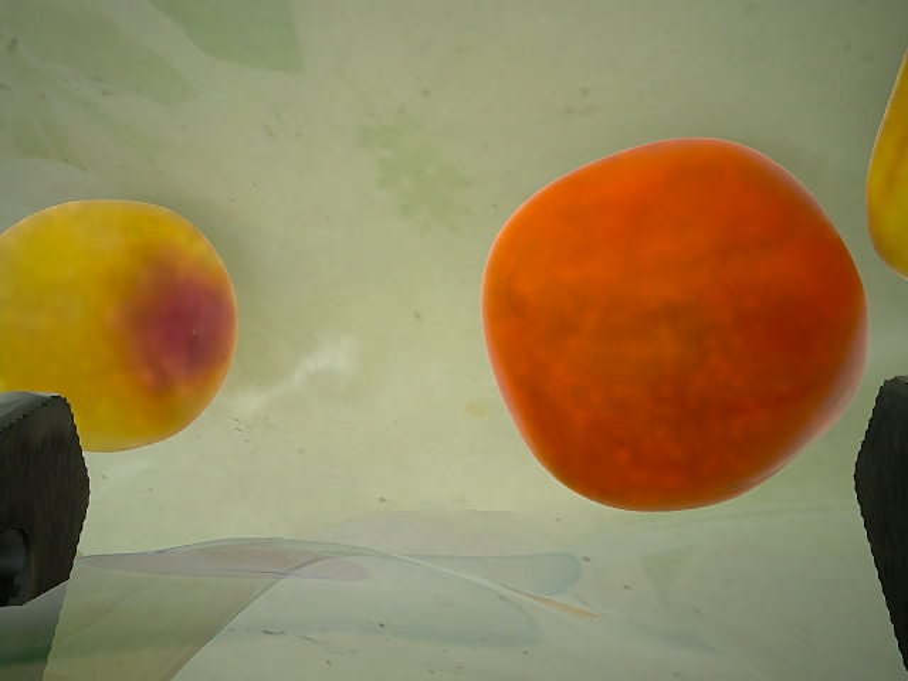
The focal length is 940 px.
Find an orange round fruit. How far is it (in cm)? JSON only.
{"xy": [612, 312], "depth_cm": 15.5}
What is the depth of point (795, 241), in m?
0.16
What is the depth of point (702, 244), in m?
0.15
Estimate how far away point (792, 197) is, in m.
0.16
